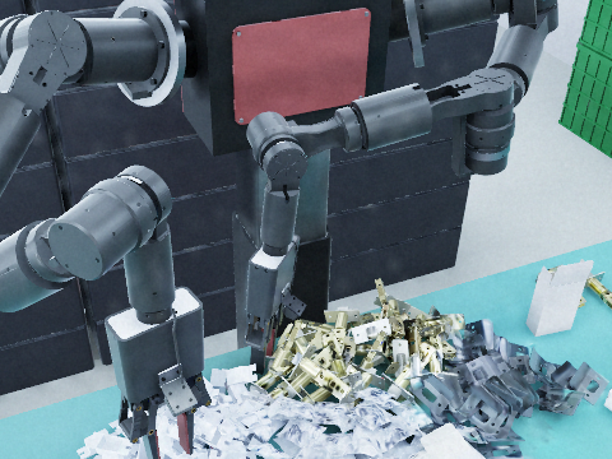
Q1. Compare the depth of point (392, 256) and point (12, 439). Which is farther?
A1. Point (392, 256)

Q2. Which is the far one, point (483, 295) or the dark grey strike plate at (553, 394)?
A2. Point (483, 295)

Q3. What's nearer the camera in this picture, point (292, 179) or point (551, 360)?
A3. Point (292, 179)

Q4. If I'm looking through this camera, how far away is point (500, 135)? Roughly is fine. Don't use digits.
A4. One hundred nine centimetres

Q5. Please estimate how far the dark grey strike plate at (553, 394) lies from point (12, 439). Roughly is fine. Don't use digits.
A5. Eighty-one centimetres

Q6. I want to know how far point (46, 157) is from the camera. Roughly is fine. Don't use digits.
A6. One hundred seventy-seven centimetres

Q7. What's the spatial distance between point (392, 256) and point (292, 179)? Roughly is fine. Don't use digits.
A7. One hundred forty-nine centimetres

